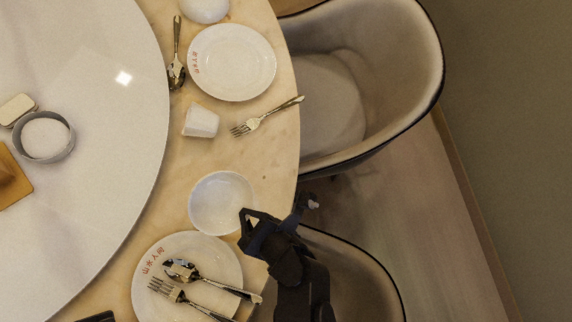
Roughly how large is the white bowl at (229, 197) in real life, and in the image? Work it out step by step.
Actual size ≈ 11.9 cm
Opposite edges: (200, 231), (239, 173)
Apparent size = √((239 - 200)² + (231 - 173)²) = 70 px
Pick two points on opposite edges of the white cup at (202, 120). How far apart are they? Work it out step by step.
Actual size ≈ 5.9 cm
Opposite edges: (198, 136), (205, 109)
Apparent size = √((205 - 198)² + (136 - 109)²) = 28 px
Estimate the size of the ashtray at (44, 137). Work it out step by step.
Actual size ≈ 10.8 cm
Opposite edges: (23, 116), (64, 158)
Apparent size = √((64 - 23)² + (158 - 116)²) = 59 px
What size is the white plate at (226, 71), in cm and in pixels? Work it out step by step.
Actual size ≈ 20.3 cm
Opposite edges: (187, 62), (276, 62)
Apparent size = 276 - 187 = 89 px
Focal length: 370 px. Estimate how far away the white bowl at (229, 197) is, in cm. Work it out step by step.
Distance = focal length × actual size / apparent size = 370 × 11.9 / 70 = 62.9 cm
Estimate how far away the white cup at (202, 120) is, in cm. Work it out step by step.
Distance = focal length × actual size / apparent size = 370 × 5.9 / 28 = 78.0 cm
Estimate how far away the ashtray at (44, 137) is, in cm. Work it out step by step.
Distance = focal length × actual size / apparent size = 370 × 10.8 / 59 = 67.7 cm
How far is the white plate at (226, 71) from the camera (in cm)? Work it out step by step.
Distance = focal length × actual size / apparent size = 370 × 20.3 / 89 = 84.4 cm
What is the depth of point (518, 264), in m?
1.529
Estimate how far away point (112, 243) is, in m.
0.686
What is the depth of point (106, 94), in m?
0.766
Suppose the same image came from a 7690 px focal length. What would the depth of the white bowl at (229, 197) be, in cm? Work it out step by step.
Distance = focal length × actual size / apparent size = 7690 × 11.9 / 70 = 1307.3 cm
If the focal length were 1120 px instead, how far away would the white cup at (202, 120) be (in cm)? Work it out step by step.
Distance = focal length × actual size / apparent size = 1120 × 5.9 / 28 = 236.0 cm
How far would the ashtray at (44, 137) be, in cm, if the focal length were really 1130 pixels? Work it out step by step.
Distance = focal length × actual size / apparent size = 1130 × 10.8 / 59 = 206.8 cm
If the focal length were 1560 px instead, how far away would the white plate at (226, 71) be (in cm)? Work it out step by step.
Distance = focal length × actual size / apparent size = 1560 × 20.3 / 89 = 355.8 cm
